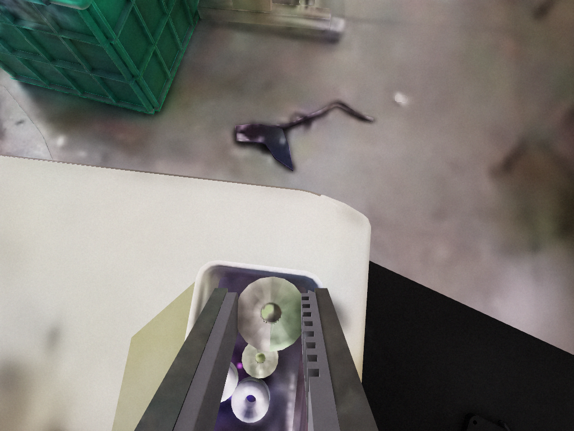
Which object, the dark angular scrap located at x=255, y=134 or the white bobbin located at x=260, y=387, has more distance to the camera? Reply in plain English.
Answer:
Of the dark angular scrap located at x=255, y=134 and the white bobbin located at x=260, y=387, the one sitting further away is the dark angular scrap.
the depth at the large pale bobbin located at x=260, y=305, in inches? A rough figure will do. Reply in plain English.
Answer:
Measured from the camera, the large pale bobbin located at x=260, y=305 is 4 inches away.
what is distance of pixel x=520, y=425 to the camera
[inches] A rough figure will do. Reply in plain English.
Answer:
Pixel x=520, y=425 appears at a camera distance of 22 inches.
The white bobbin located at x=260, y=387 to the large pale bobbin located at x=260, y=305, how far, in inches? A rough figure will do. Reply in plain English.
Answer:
The direct distance between the white bobbin located at x=260, y=387 and the large pale bobbin located at x=260, y=305 works out to 4 inches.
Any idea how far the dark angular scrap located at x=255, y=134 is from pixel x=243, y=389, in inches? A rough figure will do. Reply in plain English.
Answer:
From the dark angular scrap located at x=255, y=134 to pixel x=243, y=389 it is 36 inches.
